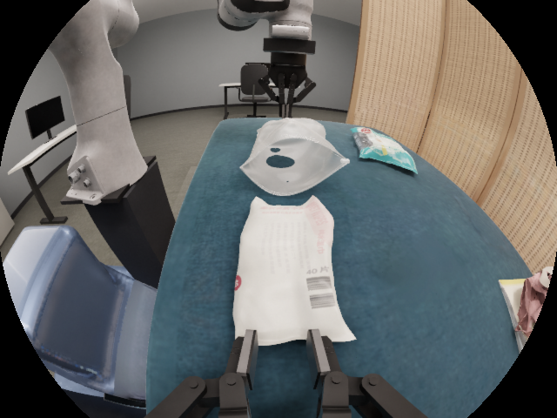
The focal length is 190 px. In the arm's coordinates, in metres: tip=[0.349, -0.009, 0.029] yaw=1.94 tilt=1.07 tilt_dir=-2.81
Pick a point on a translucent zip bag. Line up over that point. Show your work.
Translucent zip bag: pixel (300, 143)
Where the gripper would land: (279, 351)
Error right in the image: about 0.052 m
Error up in the image: about 0.414 m
Image right, in the arm's axes = (cos(yaw), sin(yaw)) = (cos(1.94), sin(1.94)) = (-0.361, 0.933)
Image up, in the arm's axes = (-sin(yaw), cos(yaw)) = (-0.933, -0.361)
Move = error right * image right + error up * image up = 0.052 * (-0.361, 0.933) + 0.414 * (-0.933, -0.361) = (-0.405, -0.101) m
Target = tip + move = (0.349, -0.009) + (-0.405, -0.101) = (-0.056, -0.110) m
Length of the move = sqrt((-0.405)^2 + (-0.101)^2) = 0.417 m
Lined up to begin with (within 0.02 m)? 0.417 >= 0.02, so no
